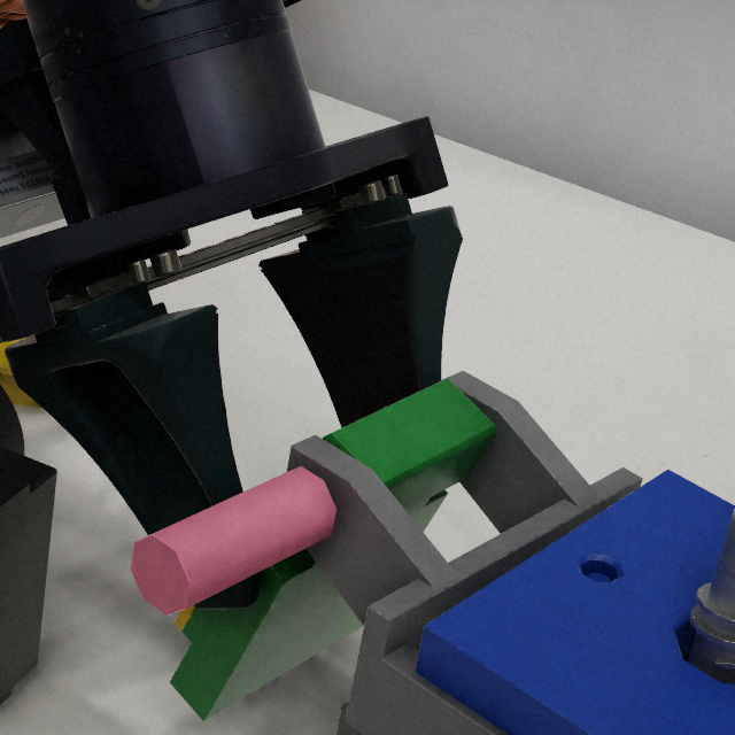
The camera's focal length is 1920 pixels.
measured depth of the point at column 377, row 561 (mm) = 403
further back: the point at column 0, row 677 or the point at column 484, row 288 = point at column 484, row 288
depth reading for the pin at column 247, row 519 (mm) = 386
